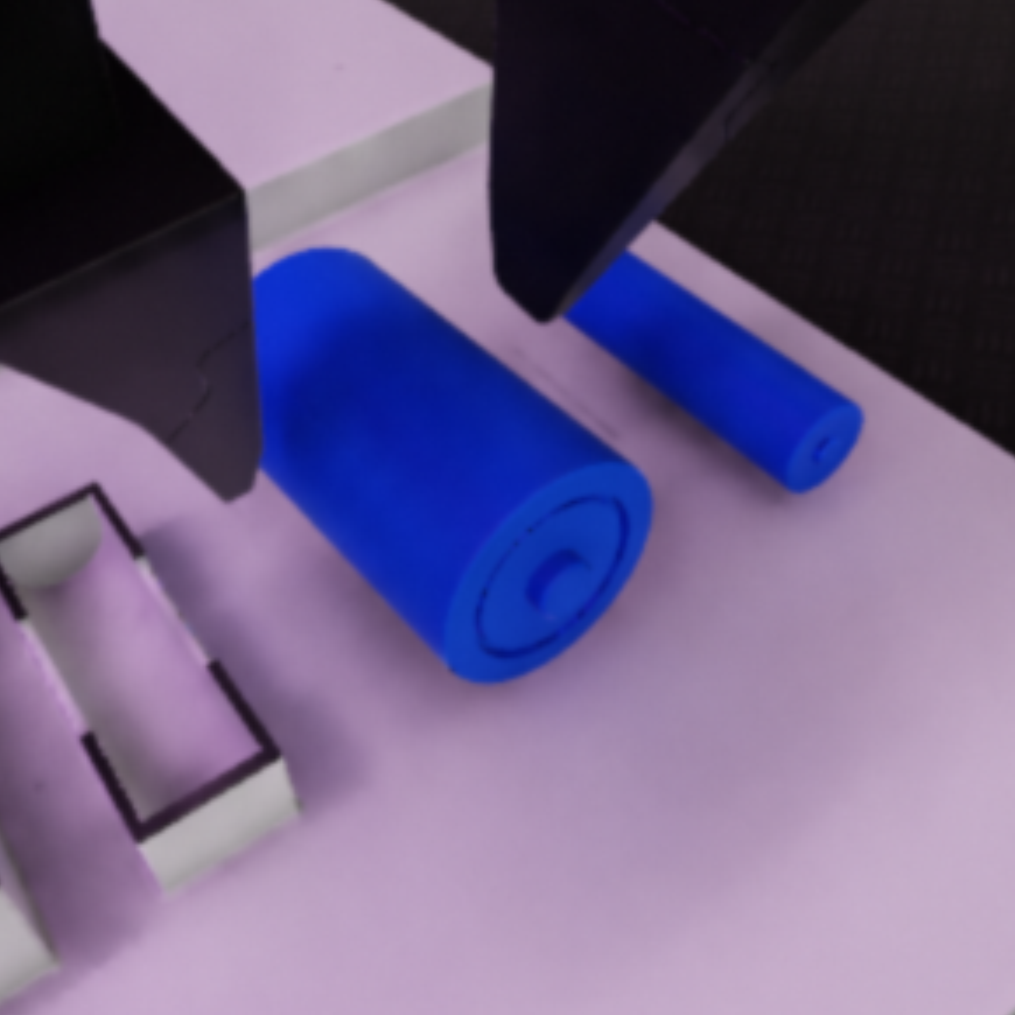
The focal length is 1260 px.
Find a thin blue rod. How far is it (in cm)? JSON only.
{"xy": [649, 302], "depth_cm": 18.8}
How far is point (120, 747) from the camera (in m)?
0.16
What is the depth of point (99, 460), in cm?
19.9
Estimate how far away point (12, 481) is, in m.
0.20
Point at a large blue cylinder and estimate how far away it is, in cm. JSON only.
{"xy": [386, 456], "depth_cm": 15.0}
